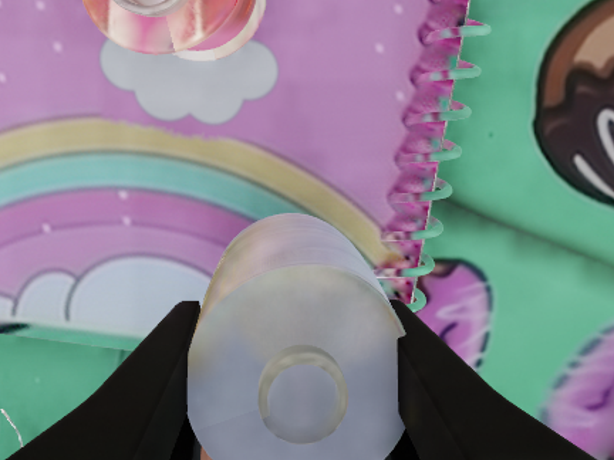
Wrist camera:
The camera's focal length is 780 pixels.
Prompt: For this image, determine the depth of the pink thread spool at pixel column 149, row 0.
[a] 5.8 centimeters
[b] 3.0 centimeters
[c] 11.2 centimeters
Response: [c]

Prompt: Taking the white thread spool at pixel column 297, row 401 as the reference, how far behind it is the spot at pixel column 427, row 210 in depth?
[a] 2.0 centimeters
[b] 4.2 centimeters
[c] 2.9 centimeters
[d] 6.1 centimeters
Response: [d]

Prompt: Can you tell how far the spot at pixel column 253, row 252 is from the camera?
[a] 3.4 centimeters
[b] 20.4 centimeters
[c] 6.2 centimeters
[d] 11.2 centimeters
Response: [d]

